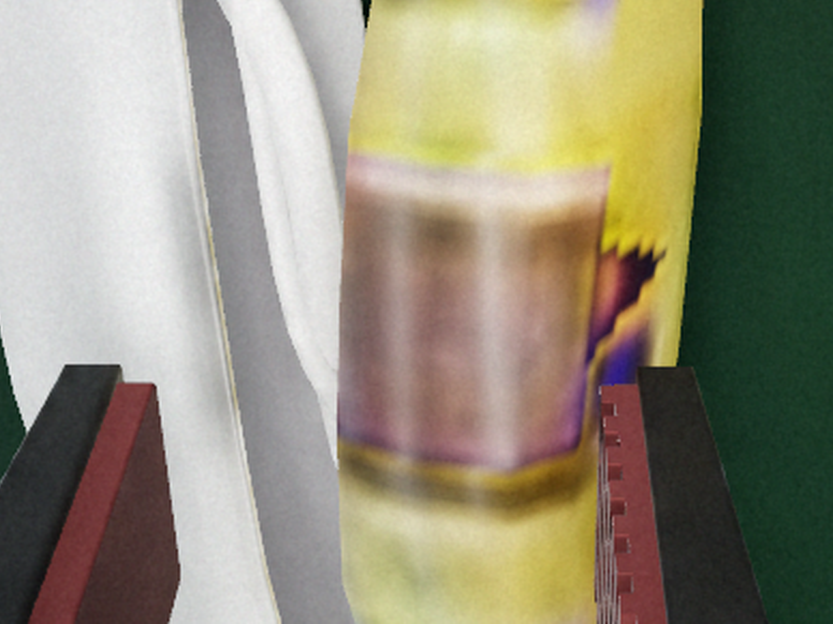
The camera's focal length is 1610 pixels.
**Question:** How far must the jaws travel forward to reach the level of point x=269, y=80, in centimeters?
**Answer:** approximately 3.2 cm

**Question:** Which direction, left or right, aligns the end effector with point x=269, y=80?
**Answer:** left

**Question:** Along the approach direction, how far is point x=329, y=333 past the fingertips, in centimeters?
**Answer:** approximately 2.6 cm

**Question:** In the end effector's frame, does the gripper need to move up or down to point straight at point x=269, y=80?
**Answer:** up

